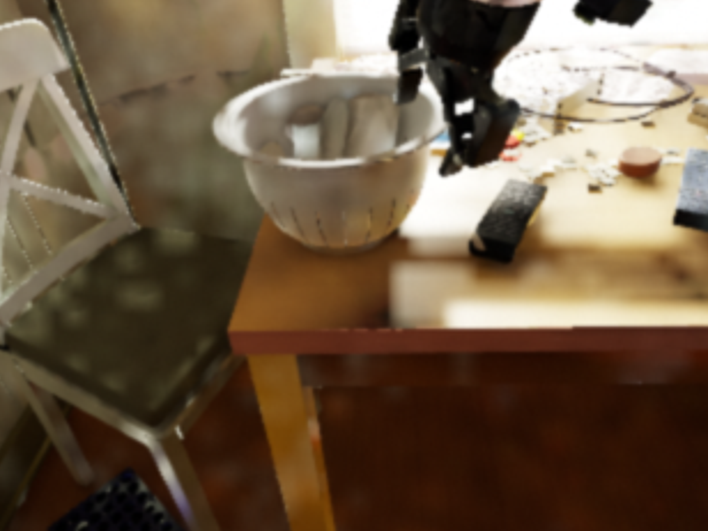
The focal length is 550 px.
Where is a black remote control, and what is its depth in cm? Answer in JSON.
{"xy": [499, 233], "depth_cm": 63.6}
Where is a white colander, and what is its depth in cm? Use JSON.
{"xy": [366, 185], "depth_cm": 55.8}
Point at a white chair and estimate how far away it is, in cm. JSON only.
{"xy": [157, 348], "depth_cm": 88.8}
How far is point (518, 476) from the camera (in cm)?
121.4
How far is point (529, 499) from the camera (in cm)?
117.1
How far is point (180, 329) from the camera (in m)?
0.919
